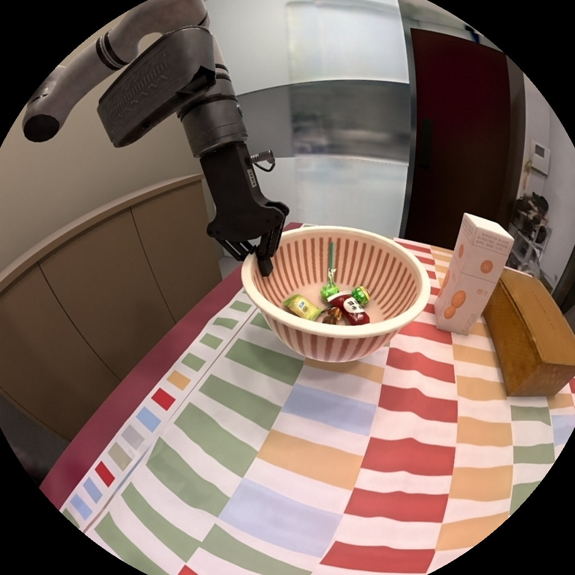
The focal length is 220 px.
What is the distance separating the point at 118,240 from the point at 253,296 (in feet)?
3.224

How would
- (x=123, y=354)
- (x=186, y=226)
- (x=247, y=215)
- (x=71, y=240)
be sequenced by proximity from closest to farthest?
(x=247, y=215) < (x=71, y=240) < (x=123, y=354) < (x=186, y=226)

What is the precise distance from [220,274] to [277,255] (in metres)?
1.357

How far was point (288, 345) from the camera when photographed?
7.93 inches

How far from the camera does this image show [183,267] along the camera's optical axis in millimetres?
1209

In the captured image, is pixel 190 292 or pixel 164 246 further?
pixel 190 292

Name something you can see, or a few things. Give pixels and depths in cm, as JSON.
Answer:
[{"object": "small lime candy packet", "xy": [311, 310], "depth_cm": 26.4}, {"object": "brown box", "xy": [507, 328], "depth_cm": 23.1}, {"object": "green lollipop", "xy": [325, 293], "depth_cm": 27.5}, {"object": "dark red candy packet", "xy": [342, 302], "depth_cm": 25.7}]

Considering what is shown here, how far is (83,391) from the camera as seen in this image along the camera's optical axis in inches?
25.72

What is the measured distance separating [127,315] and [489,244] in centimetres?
129.7

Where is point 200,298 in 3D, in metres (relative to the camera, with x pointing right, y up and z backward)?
(-0.586, -0.073, -1.398)

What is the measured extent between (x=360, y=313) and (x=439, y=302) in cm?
20.7

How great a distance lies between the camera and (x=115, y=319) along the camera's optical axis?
2.747 ft

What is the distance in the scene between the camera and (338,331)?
14.3cm

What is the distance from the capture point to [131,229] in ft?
2.736

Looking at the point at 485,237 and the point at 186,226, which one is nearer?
the point at 485,237

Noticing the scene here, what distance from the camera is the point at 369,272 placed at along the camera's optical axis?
0.935ft

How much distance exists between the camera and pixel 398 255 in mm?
240

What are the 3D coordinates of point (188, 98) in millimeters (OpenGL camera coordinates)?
(-59, 112, -87)
